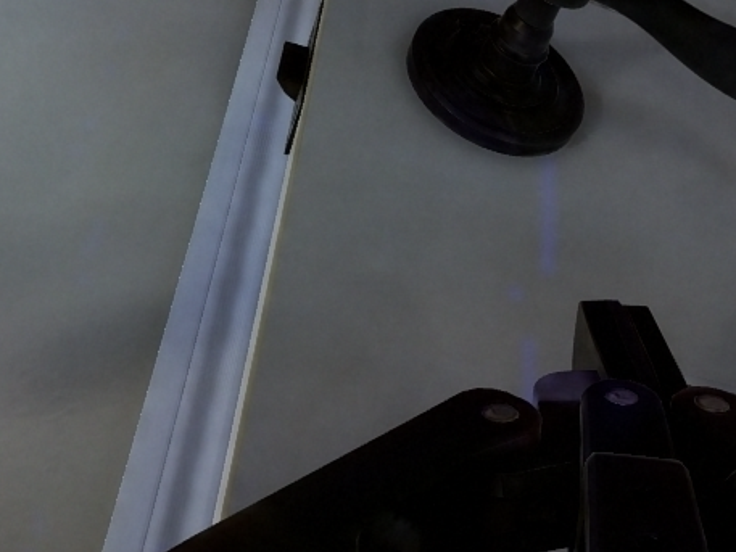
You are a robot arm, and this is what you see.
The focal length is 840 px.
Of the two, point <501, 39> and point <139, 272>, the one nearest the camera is point <501, 39>.
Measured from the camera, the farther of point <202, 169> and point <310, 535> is point <202, 169>.
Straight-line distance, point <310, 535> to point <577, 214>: twenty centimetres.
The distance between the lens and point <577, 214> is twenty-seven centimetres.
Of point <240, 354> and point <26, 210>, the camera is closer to point <240, 354>.
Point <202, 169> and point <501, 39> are thirty-seven centimetres apart.
